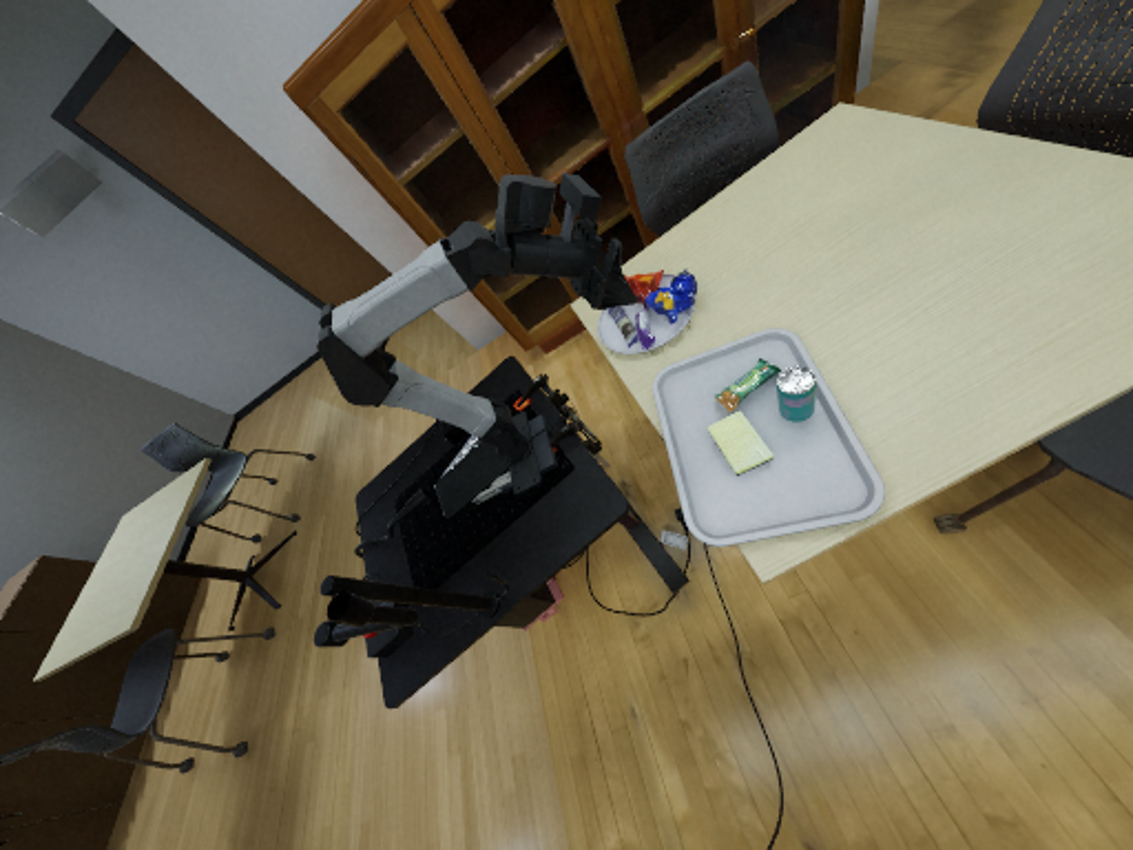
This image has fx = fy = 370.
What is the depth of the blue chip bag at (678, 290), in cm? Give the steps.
True size ≈ 12.2 cm
Edges: (657, 312), (694, 275)
Size in pixels = sqrt((694 - 657)^2 + (312 - 275)^2) = 52 px
Distance from the camera = focal length * true size / size in pixels = 370 * 12.2 / 52 = 86.8 cm
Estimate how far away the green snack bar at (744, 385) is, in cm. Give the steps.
True size ≈ 12.4 cm
Edges: (720, 404), (772, 365)
Size in pixels = sqrt((772 - 720)^2 + (404 - 365)^2) = 65 px
Distance from the camera = focal length * true size / size in pixels = 370 * 12.4 / 65 = 70.6 cm
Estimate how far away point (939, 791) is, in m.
0.859
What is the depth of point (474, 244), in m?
0.476
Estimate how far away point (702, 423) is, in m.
0.773
